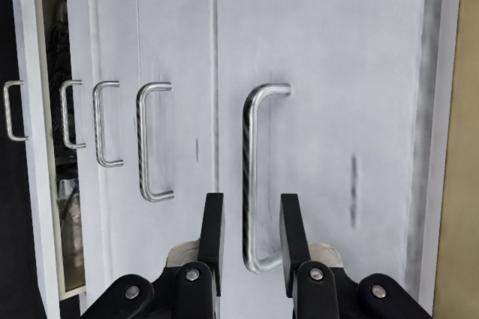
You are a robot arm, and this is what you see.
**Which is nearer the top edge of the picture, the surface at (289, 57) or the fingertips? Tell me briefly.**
The surface at (289, 57) is closer to the top edge than the fingertips.

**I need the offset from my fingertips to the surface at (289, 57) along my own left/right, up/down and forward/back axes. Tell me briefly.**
About 0.021 metres to the right, 0.054 metres up and 0.060 metres forward.

